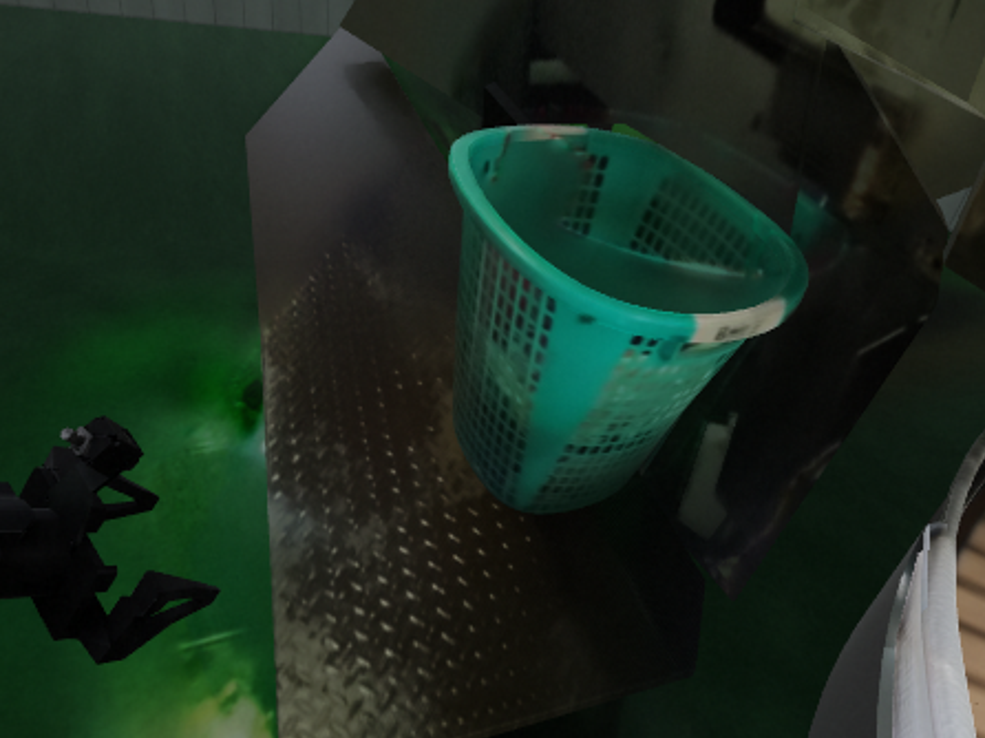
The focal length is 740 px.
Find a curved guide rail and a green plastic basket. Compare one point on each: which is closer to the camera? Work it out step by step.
Curved guide rail: at (952, 725), depth ≈ 34.4 cm
Green plastic basket: at (628, 286), depth ≈ 122.8 cm
Comparison: 34.4 < 122.8
Answer: curved guide rail
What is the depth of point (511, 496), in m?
1.018
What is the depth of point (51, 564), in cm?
45.7
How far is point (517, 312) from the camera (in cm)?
70.6
